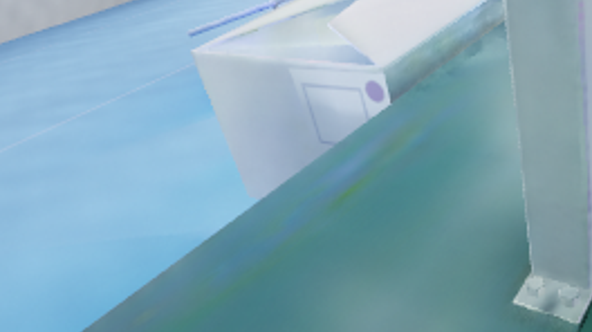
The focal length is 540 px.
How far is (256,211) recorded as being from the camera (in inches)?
17.81

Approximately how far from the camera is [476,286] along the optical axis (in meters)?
0.299

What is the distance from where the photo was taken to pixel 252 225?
43.7 cm

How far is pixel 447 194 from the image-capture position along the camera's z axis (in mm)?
386

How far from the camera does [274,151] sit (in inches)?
31.26

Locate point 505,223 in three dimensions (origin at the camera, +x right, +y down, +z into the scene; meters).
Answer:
(0.138, 0.038, 0.336)

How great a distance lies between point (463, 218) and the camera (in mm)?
355

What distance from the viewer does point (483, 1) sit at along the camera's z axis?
65.8 cm

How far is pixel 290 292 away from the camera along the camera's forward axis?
352 millimetres

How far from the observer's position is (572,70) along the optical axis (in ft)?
0.681

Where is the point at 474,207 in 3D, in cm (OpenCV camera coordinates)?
(12.5, 2.9, 36.2)

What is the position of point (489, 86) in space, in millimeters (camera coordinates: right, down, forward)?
(200, -82, 526)
